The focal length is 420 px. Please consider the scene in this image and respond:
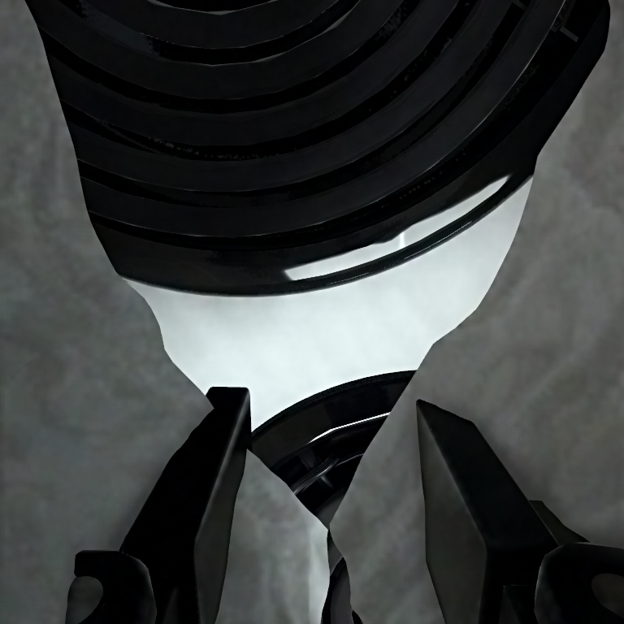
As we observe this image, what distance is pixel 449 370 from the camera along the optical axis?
68mm

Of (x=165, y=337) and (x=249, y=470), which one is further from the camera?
(x=165, y=337)

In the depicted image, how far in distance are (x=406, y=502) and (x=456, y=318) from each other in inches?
3.30

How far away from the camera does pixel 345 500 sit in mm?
74

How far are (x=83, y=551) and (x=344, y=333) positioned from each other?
0.109 m

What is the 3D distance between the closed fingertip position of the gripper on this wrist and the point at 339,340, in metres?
0.064

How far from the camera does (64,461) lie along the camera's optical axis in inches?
1.59

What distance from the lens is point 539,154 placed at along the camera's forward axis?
0.227ft

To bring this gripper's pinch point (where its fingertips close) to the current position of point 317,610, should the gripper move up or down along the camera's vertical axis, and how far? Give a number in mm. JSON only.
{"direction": "down", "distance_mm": 32}

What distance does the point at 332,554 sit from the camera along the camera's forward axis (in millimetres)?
152

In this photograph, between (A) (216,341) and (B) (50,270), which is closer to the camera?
(B) (50,270)

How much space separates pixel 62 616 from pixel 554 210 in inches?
2.91

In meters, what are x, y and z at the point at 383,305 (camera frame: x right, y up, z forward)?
(0.024, 0.002, 0.138)

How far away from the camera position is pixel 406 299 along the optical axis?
0.138 meters

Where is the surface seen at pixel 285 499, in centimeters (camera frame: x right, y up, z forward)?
(-0.5, -3.5, 7.8)

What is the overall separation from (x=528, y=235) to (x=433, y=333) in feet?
0.252

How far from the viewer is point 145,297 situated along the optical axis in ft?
0.451

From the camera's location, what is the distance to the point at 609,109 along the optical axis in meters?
0.053

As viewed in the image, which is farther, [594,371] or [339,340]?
[339,340]

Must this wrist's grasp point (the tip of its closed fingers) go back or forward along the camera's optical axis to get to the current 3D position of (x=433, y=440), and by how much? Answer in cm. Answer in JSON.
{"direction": "back", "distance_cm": 1.9}

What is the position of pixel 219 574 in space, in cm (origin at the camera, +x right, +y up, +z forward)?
(-1.1, -3.3, 5.2)

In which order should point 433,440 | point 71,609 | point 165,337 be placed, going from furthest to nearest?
point 165,337 → point 433,440 → point 71,609

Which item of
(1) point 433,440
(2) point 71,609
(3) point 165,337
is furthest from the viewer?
(3) point 165,337

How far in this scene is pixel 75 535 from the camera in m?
0.038

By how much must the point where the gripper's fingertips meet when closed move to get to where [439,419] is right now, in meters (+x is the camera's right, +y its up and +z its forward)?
(0.016, 0.008, -0.016)

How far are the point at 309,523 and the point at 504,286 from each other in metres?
0.059

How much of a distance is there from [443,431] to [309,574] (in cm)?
4.3
